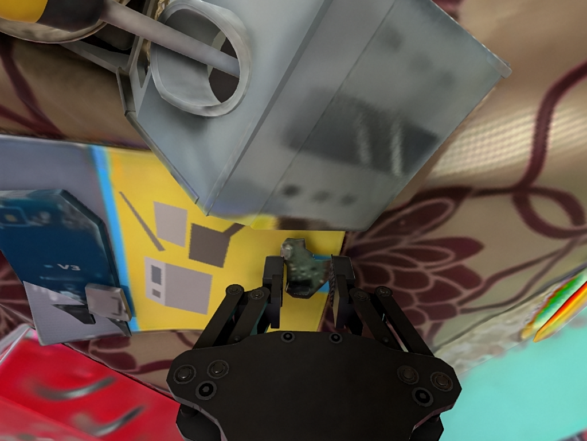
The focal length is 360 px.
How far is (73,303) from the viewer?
0.724 feet

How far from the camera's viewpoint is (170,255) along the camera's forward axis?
0.667ft

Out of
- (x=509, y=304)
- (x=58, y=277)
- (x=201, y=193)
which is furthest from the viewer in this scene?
(x=509, y=304)

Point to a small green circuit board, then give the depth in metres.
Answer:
[310, 278], 0.183 metres

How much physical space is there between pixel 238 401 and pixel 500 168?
5.78 inches

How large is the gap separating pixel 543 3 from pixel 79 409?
12.64 inches

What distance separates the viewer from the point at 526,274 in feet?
0.741

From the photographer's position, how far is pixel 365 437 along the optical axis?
98 millimetres

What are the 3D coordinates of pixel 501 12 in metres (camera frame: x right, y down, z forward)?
(0.076, -0.076, 0.132)

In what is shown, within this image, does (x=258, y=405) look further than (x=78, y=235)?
No

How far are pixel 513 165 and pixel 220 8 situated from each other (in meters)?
0.145

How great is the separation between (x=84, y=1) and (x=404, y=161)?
9.1 centimetres

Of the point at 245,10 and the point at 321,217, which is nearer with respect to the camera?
the point at 245,10

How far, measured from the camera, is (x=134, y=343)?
0.798 feet

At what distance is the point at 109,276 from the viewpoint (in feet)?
0.675

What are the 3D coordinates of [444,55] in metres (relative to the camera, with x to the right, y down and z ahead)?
(0.037, -0.040, 0.089)

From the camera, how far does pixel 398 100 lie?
9.3 centimetres

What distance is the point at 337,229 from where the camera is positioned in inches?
5.13
